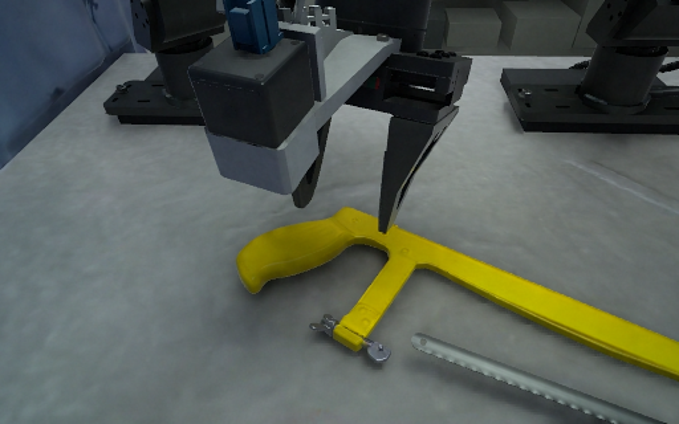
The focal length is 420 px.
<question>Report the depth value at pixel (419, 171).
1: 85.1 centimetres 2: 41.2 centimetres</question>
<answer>2</answer>
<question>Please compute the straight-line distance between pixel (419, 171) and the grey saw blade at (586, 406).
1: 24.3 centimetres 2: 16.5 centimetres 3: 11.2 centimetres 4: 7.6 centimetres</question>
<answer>1</answer>
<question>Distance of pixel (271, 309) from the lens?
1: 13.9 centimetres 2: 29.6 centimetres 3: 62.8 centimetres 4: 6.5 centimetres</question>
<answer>2</answer>
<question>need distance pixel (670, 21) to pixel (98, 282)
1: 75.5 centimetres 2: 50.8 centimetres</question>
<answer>2</answer>
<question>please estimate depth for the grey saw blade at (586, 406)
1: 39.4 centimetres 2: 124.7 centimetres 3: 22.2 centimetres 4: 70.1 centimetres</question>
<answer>3</answer>
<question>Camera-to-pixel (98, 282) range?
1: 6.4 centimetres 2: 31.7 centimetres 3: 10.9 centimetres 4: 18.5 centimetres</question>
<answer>2</answer>
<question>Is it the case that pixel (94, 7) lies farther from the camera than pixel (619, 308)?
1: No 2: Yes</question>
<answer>2</answer>
